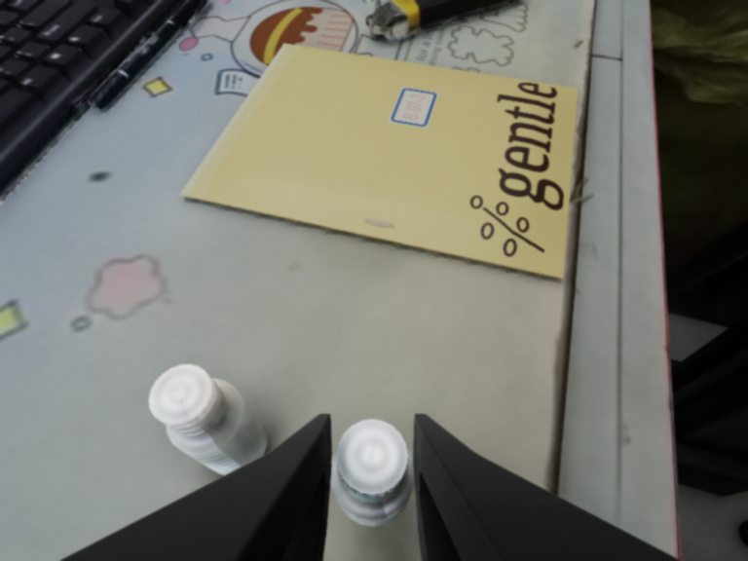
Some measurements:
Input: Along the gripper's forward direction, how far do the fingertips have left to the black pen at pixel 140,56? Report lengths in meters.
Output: 0.24 m.
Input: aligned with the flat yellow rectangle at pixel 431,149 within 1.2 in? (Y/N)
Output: N.
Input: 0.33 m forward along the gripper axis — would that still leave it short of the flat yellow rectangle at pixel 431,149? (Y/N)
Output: N.
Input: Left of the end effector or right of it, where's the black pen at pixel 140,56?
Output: Left.
